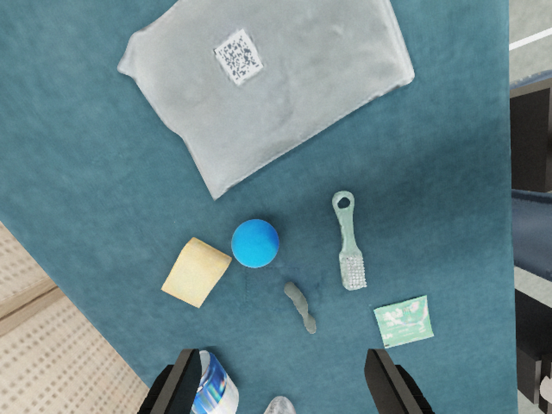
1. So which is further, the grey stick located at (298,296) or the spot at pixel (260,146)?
the grey stick located at (298,296)
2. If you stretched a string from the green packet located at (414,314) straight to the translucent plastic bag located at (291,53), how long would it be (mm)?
about 429 millimetres
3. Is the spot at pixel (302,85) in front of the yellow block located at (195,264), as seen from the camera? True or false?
true
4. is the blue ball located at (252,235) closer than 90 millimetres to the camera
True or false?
false
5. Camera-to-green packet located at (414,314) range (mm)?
about 290 millimetres
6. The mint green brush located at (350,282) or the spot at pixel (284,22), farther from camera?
the mint green brush located at (350,282)
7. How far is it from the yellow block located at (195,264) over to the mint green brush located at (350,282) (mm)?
about 237 millimetres
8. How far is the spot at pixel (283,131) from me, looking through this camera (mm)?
about 204 millimetres
